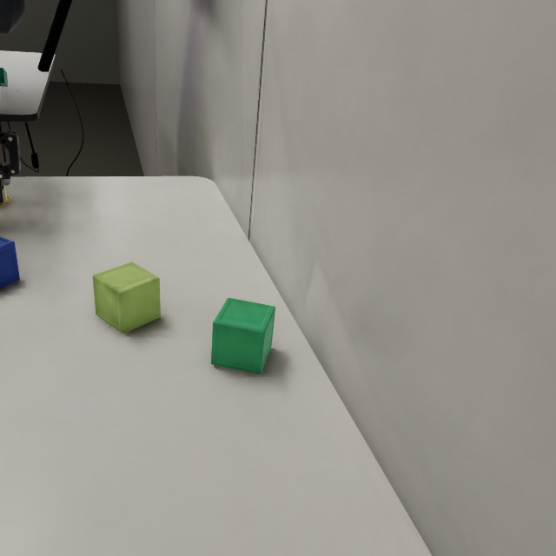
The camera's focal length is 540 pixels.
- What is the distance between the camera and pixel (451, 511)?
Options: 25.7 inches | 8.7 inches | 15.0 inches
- 15.0 inches
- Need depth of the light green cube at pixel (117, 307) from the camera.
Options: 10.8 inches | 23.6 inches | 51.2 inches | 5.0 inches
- 23.6 inches
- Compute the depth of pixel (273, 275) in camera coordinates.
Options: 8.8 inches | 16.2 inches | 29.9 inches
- 29.9 inches
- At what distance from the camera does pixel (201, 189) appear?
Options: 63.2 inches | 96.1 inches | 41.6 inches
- 41.6 inches
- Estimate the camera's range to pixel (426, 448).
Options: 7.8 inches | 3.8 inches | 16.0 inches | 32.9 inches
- 16.0 inches
